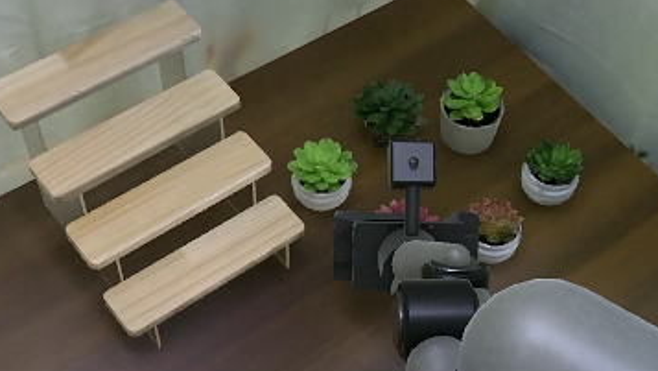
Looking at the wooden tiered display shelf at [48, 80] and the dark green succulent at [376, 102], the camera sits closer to the wooden tiered display shelf.
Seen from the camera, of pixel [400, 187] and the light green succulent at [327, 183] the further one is the light green succulent at [327, 183].
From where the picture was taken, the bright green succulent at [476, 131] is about 1190 millimetres away.
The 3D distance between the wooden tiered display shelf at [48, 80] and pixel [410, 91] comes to 391 millimetres.
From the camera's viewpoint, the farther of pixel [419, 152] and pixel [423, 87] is pixel [423, 87].
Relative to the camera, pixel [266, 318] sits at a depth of 1099 millimetres.
